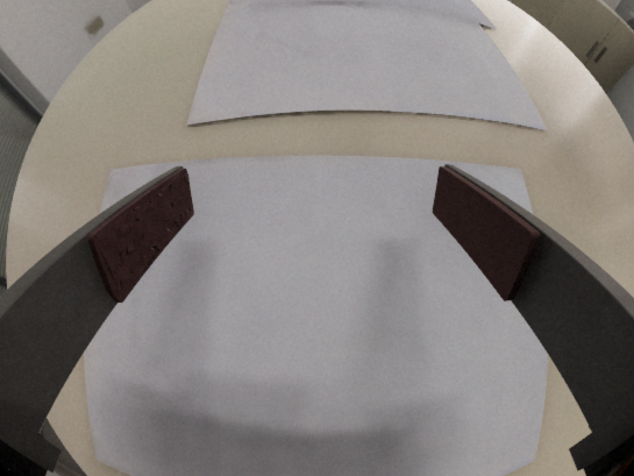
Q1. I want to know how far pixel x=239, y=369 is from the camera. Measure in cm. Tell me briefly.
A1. About 11.8 cm from the camera.

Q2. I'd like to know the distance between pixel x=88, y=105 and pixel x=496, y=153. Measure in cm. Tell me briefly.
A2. I'd say 35.6 cm.

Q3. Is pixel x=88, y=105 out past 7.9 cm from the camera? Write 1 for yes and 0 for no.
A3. 1

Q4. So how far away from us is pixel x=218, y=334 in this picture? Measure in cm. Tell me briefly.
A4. Roughly 12.3 cm.

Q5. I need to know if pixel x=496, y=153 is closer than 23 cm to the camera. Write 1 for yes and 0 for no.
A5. 1

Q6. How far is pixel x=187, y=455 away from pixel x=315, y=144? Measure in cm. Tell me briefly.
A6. Approximately 19.4 cm.

